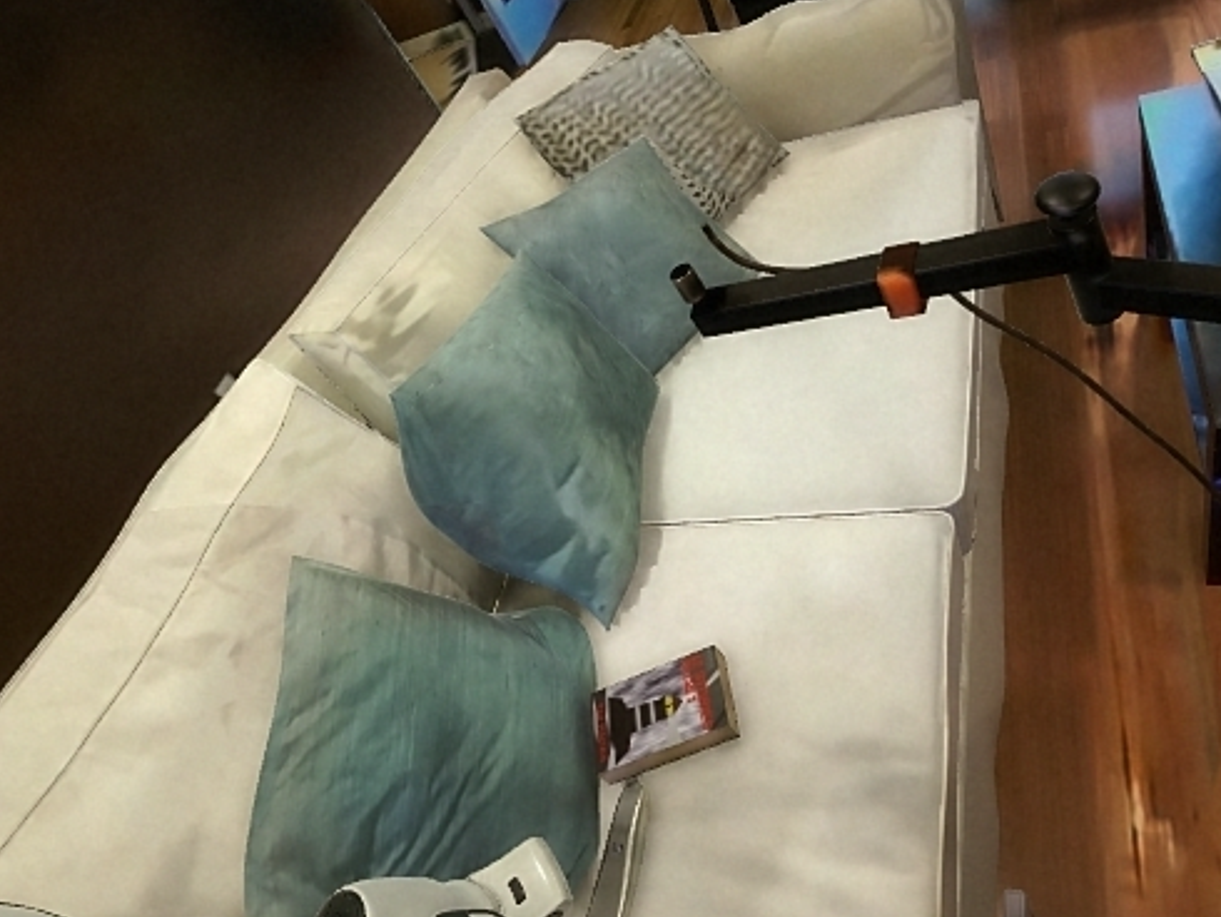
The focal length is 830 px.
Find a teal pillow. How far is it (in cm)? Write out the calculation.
Position in the image: (527, 407)
Edge pixels: (436, 349), (640, 532)
Span in the image = √((640 - 436)² + (532 - 349)²) = 274 px
Actual span ≈ 36.1 cm
Depth = focal length · actual span / span in the image = 830 · 36.1 / 274 = 109.4 cm
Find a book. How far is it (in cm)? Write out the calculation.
Position in the image: (679, 728)
Edge pixels: (593, 740), (729, 689)
Span in the image = √((729 - 593)² + (740 - 689)²) = 145 px
Actual span ≈ 17.7 cm
Depth = focal length · actual span / span in the image = 830 · 17.7 / 145 = 101.3 cm
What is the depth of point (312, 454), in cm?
107.2
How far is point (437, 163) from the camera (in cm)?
149.6
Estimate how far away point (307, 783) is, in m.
0.86
